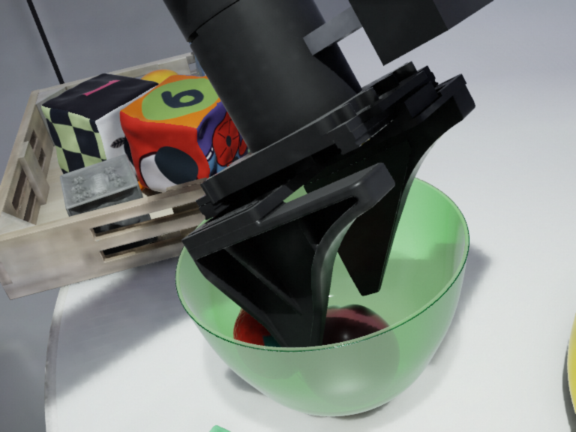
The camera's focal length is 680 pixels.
point (1,421) z distance from camera ... 47 in.
point (83,421) camera depth ... 15 in.
front-most of point (341,238), point (467,85) ... Point (341,238).
point (83,421) to point (439,425) dist ... 8 in.
camera depth of point (439,425) ... 14 in.
depth reading for point (331,151) ... 12 in.
3D dist point (341,238) to point (331,151) ... 2 in.
